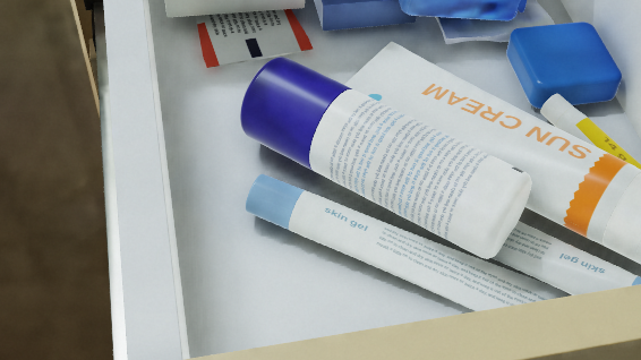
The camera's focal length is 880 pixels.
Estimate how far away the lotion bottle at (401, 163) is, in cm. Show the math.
True size ≈ 12.1 cm
Edge pixels: (248, 86), (517, 221)
Apparent size = √((517 - 248)² + (221 - 86)²) = 301 px
Depth = focal length × true size / apparent size = 880 × 12.1 / 301 = 35.4 cm
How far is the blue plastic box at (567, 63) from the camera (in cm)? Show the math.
True size ≈ 4.7 cm
Edge pixels: (513, 69), (613, 59)
Apparent size = √((613 - 513)² + (69 - 59)²) = 100 px
Depth = focal length × true size / apparent size = 880 × 4.7 / 100 = 41.4 cm
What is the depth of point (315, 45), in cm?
42.7
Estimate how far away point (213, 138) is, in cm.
38.3
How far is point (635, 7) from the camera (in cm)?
39.1
